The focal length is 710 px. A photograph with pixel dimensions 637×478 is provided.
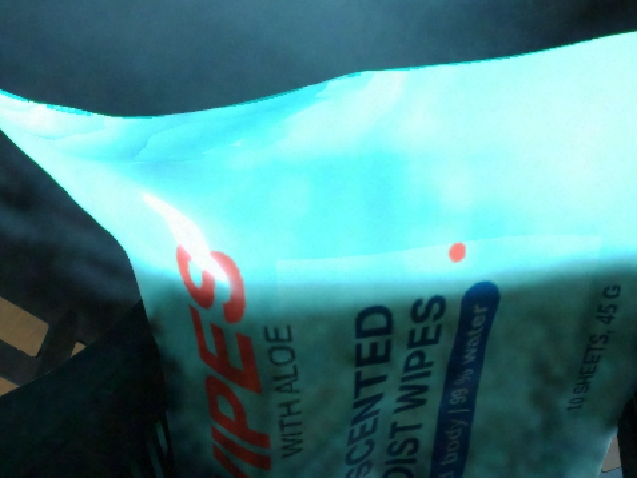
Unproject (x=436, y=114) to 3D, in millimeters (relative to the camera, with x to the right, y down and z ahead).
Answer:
(12, -13, 73)

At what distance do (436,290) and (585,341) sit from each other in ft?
0.076

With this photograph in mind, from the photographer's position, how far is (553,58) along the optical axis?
0.071 m

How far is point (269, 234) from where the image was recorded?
72 mm

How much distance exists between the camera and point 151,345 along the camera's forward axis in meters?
0.083

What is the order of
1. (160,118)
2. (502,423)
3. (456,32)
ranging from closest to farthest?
1. (160,118)
2. (502,423)
3. (456,32)

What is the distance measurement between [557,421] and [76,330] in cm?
18.0

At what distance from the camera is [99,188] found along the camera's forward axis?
2.83 inches

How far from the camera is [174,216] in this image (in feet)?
0.235

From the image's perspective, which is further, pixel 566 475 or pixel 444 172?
pixel 566 475

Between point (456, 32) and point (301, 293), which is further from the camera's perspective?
point (456, 32)

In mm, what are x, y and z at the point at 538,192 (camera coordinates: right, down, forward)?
(24, -5, 77)

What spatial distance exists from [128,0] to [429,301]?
13.5 centimetres

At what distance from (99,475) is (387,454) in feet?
0.121

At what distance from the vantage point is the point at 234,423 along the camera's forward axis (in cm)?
7.9

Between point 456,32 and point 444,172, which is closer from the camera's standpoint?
point 444,172

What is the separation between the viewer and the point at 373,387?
81 mm

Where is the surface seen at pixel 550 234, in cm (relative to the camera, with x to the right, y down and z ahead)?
(2.6, -0.1, 7.7)

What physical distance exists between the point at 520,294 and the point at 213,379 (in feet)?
0.116

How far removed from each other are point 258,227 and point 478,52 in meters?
0.134

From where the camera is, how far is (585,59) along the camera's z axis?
0.072 m

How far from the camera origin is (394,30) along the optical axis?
0.183m

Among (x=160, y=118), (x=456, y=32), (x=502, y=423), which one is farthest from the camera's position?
(x=456, y=32)
